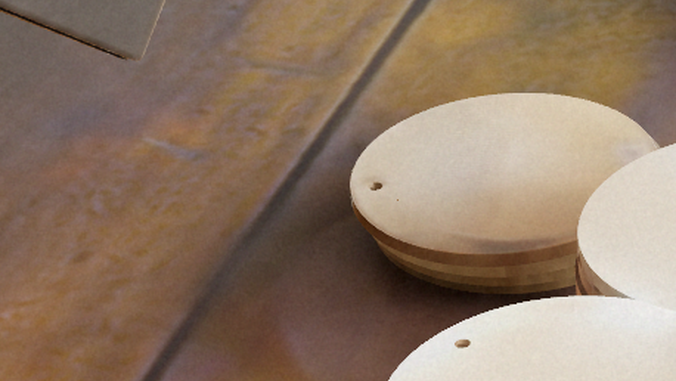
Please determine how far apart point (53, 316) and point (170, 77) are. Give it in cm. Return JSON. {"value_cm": 7.6}
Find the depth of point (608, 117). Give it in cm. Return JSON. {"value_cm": 54.6}
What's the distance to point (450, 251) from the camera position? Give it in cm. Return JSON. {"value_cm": 51.7}
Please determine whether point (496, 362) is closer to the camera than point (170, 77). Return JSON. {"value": true}
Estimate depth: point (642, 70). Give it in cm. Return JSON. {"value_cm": 58.0}
